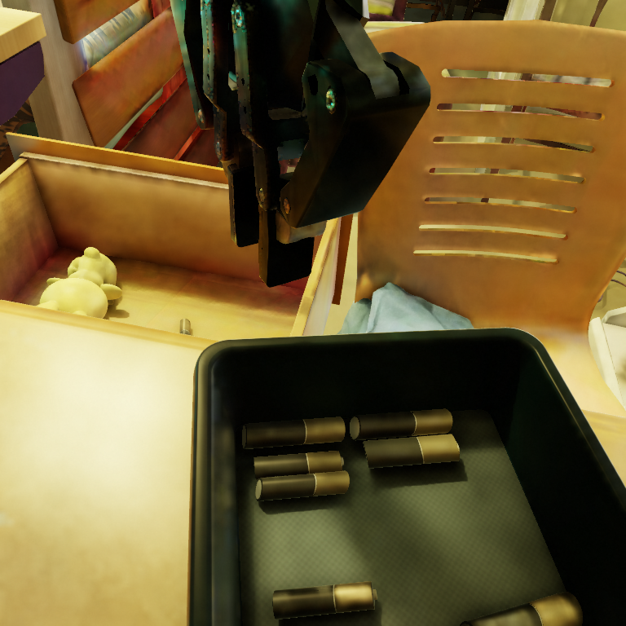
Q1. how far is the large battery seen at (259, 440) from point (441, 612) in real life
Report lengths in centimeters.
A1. 10.8 centimeters

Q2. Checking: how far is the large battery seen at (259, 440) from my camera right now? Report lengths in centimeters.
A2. 27.1 centimeters

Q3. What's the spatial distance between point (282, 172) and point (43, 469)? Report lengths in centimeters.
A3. 149.2 centimeters

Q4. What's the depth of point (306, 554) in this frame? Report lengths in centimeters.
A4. 24.6 centimeters

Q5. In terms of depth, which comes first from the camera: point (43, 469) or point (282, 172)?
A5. point (43, 469)

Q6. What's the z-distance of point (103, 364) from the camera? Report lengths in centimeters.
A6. 31.7 centimeters

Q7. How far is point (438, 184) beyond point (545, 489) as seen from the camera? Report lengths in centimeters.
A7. 50.1 centimeters

